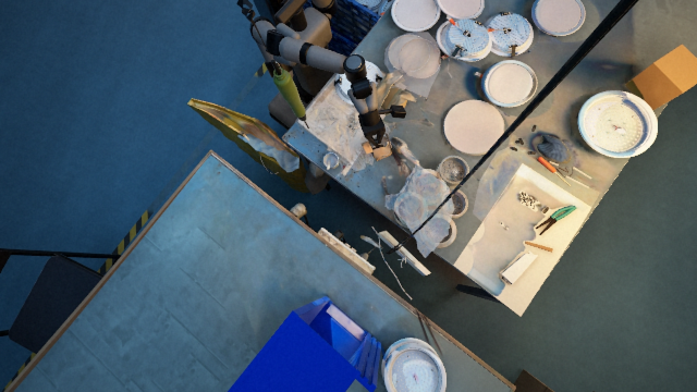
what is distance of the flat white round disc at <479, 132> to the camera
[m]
1.19
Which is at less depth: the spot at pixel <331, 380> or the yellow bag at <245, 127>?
spot at pixel <331, 380>
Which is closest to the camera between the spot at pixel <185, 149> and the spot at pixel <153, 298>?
spot at pixel <153, 298>
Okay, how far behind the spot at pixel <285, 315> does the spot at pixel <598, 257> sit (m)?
0.71
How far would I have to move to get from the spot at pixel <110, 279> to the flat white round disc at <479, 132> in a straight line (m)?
1.37
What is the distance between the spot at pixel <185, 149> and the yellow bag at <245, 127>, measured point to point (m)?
0.96
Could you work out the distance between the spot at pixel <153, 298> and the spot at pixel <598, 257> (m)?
2.09
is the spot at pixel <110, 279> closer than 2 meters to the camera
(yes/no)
yes
